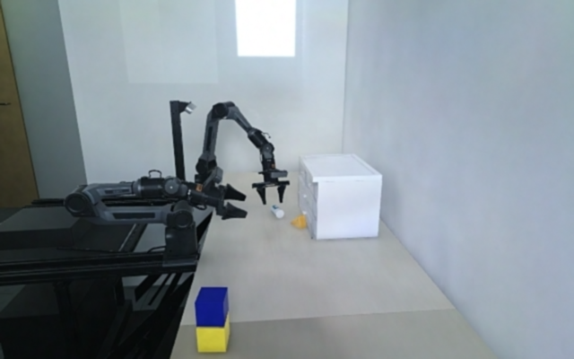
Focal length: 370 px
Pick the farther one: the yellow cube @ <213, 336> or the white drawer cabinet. Probably the white drawer cabinet.
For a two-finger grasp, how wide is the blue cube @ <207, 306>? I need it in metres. About 0.077 m across.
